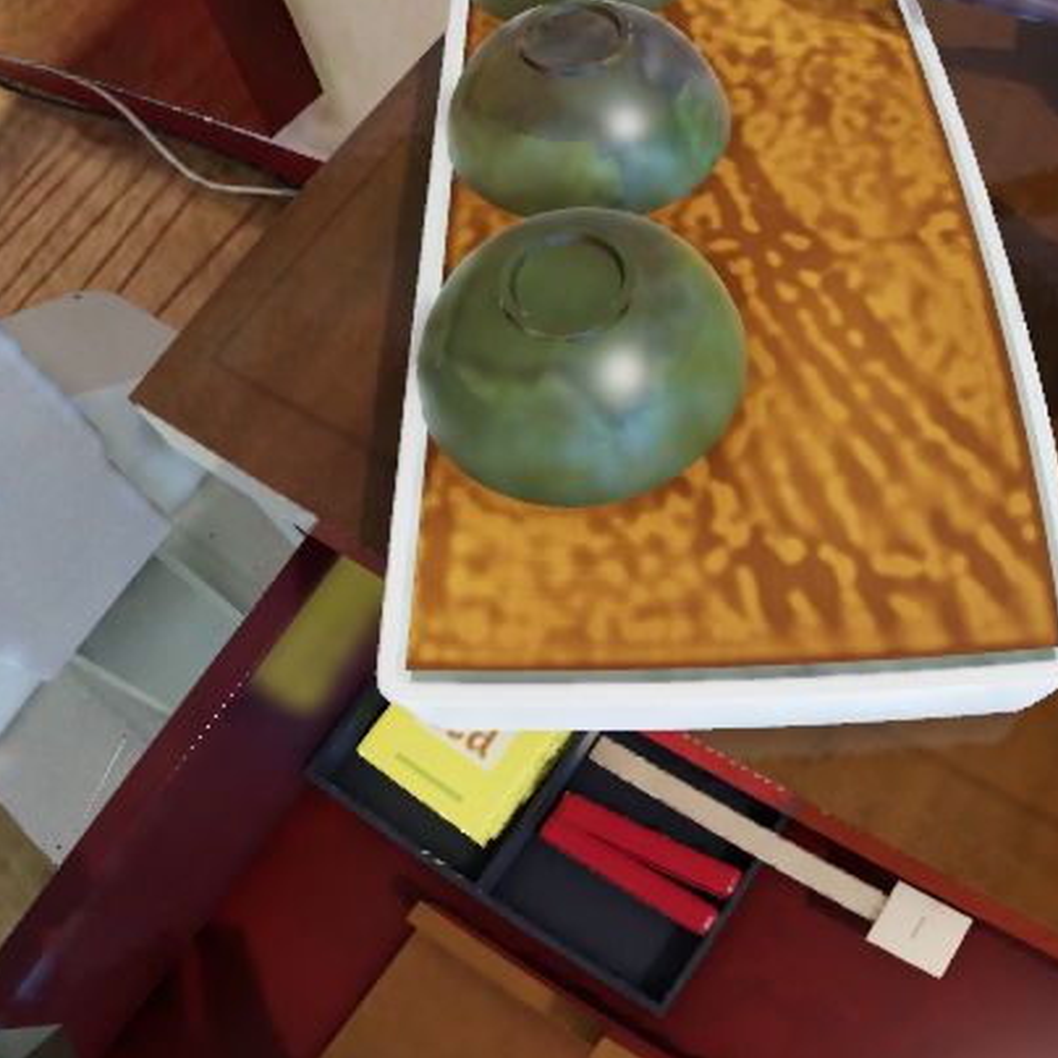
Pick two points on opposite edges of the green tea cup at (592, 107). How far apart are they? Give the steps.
Actual size: about 7.7 cm
Edge pixels: (450, 107), (727, 107)
Apparent size = 727 - 450 = 277 px
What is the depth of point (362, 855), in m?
0.40
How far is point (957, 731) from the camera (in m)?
0.20
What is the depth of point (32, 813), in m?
0.89
